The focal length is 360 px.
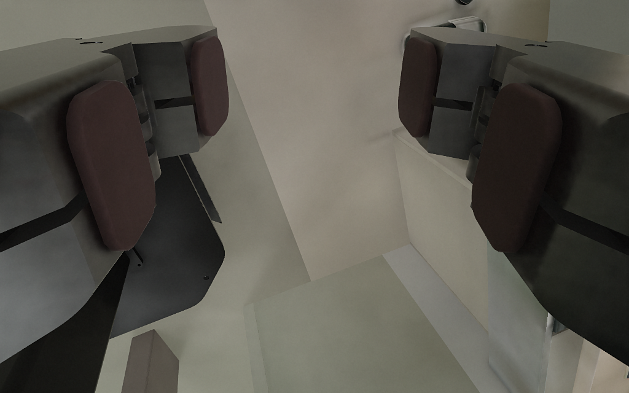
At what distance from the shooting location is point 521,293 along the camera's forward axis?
66.0cm

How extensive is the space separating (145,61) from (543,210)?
100mm

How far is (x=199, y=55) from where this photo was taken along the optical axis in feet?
0.353

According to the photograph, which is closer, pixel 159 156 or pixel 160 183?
pixel 159 156

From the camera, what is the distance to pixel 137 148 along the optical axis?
74mm

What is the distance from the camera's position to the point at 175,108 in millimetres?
108

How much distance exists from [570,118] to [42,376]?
0.586 metres

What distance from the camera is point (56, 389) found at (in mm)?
460

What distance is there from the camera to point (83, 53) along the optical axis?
2.92 inches

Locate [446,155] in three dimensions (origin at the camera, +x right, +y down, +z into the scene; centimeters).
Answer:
(4.2, -1.3, 11.5)

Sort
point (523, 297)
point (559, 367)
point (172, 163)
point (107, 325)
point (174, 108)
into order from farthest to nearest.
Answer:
point (559, 367), point (172, 163), point (523, 297), point (107, 325), point (174, 108)

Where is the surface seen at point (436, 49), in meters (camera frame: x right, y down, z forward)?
(0.036, -0.043, 0.108)

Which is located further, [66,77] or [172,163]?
[172,163]

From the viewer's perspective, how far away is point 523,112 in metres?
0.062

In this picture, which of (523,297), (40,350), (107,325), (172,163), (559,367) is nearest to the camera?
(40,350)

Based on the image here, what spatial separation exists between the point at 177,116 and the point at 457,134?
0.084m

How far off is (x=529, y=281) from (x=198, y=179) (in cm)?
88.9

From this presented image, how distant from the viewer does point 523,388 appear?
797 mm

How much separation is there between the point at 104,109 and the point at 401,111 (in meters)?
0.103

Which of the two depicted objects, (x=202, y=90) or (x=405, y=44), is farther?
(x=405, y=44)

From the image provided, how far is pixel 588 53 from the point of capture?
0.078 m

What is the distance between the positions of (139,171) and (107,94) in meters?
0.017

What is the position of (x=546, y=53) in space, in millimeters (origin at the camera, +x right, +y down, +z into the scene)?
(49, -31, 78)
